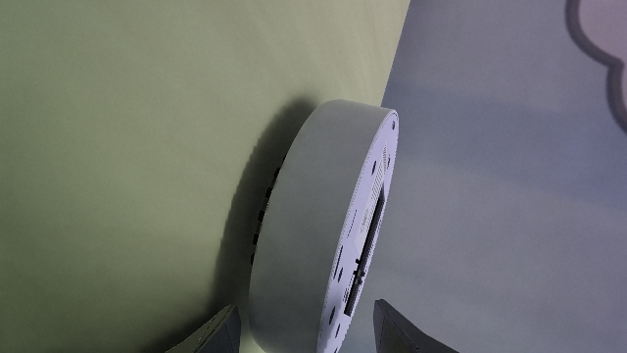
If the jaws kept going straight ahead, would they pass within 0.7 in of the point at [371, 190]?
no
I need the approach-axis distance from the fingertips to the point at [303, 13]. I need it in inches.
2.6
Is the closest approach of the TCP's axis to the point at [303, 13] within 1 in?
no
Relative to the gripper, is the point at [367, 52] on the left?
no
